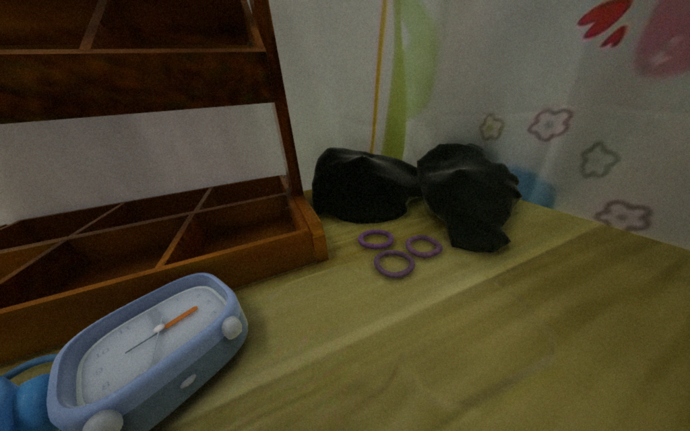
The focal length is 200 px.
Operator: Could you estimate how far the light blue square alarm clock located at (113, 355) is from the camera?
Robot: 12.0 centimetres
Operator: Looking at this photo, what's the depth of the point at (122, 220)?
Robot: 33.0 centimetres
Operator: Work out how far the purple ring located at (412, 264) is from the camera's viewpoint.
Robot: 20.9 centimetres
